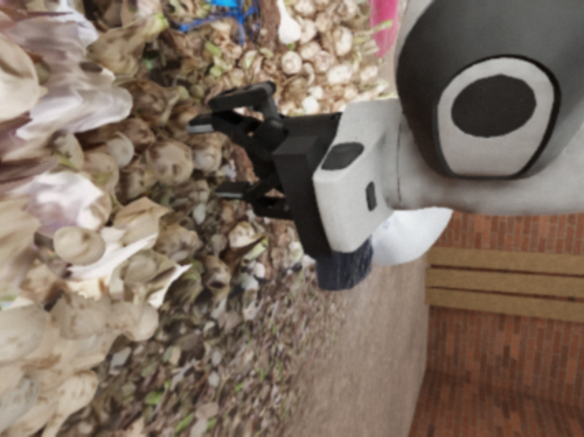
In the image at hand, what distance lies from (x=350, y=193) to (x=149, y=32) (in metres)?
0.288

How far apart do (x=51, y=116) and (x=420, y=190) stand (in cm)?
22.0

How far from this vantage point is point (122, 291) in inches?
10.17

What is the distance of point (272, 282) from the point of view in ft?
2.270

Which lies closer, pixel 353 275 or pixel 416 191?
pixel 416 191

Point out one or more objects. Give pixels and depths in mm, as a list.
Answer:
- garlic bulb (163,154): 372 mm

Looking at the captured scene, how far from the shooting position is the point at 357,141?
0.724 feet

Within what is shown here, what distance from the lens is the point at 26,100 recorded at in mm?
149

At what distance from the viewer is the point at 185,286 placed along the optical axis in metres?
0.364

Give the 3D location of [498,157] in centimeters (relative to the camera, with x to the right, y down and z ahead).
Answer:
(10.4, -3.0, 16.0)

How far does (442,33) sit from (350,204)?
4.12 inches

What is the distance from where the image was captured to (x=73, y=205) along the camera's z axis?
179 millimetres

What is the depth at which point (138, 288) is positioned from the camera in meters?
0.275

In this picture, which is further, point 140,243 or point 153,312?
point 153,312

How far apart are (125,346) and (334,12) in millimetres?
780

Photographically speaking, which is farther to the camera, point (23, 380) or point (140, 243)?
point (23, 380)

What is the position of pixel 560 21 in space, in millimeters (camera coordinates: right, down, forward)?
(96, -71, 113)

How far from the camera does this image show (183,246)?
359 mm
